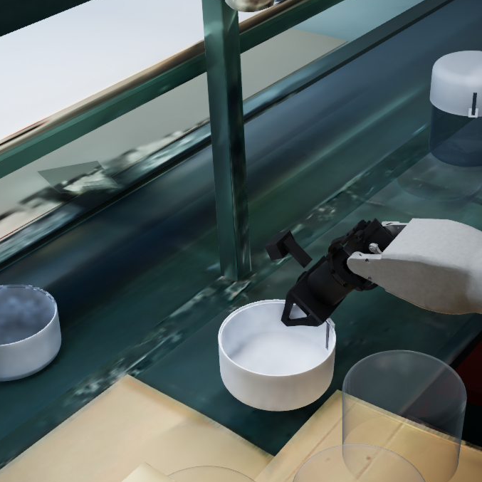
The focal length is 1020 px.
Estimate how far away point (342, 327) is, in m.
1.677
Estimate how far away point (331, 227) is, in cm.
194.9
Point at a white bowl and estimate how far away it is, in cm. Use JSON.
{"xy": [273, 366], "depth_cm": 153.3}
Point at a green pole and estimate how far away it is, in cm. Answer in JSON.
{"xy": [231, 219], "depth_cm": 174.3}
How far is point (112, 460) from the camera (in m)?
1.432
